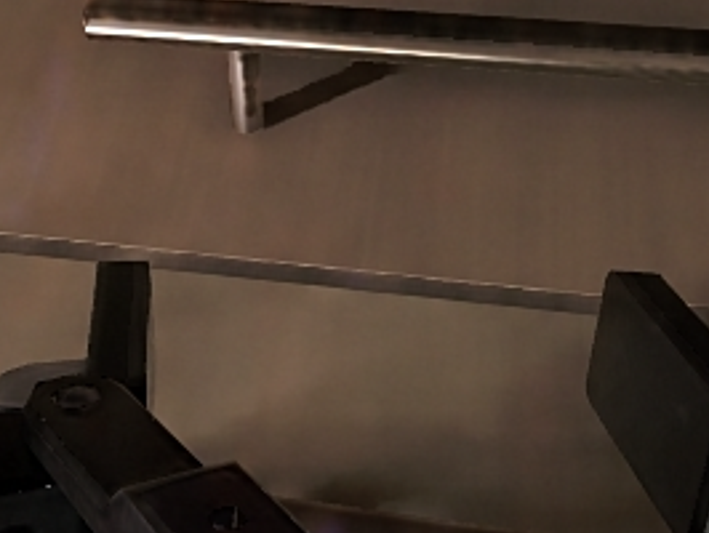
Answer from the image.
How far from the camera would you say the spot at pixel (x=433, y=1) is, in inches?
12.5
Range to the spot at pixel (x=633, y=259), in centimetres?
26.6
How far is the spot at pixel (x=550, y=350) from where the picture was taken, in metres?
0.251
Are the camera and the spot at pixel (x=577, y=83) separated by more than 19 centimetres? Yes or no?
yes
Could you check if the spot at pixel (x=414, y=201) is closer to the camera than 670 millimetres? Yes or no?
yes
